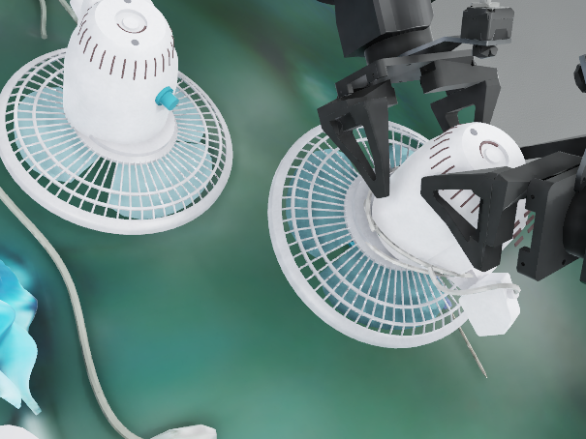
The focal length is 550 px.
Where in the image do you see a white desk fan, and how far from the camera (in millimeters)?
[116, 117], 466 millimeters

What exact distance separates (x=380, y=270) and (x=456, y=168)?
0.137 m

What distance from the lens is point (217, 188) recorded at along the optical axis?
546 millimetres

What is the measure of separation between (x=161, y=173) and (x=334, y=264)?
0.640 feet

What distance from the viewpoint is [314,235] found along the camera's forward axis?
0.457m

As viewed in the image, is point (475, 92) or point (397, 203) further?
point (475, 92)

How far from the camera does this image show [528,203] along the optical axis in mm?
324

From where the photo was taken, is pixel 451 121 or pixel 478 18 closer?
pixel 478 18

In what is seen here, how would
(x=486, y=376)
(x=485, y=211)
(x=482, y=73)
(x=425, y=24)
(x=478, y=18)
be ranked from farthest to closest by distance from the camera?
1. (x=486, y=376)
2. (x=482, y=73)
3. (x=425, y=24)
4. (x=478, y=18)
5. (x=485, y=211)

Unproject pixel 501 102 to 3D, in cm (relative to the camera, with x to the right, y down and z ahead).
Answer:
(81.7, -46.1, 215.4)

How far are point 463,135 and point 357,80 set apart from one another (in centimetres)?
9.9

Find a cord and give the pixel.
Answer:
[44, 19]

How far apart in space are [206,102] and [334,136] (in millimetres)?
197

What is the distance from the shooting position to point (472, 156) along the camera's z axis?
385 millimetres

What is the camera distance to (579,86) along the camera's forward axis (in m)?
0.324

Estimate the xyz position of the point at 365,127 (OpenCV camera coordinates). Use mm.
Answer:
(54, -69, 410)

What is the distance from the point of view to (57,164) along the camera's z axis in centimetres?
47.8

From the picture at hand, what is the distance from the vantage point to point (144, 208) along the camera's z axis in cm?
49.2

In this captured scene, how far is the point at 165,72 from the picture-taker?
45.6 centimetres
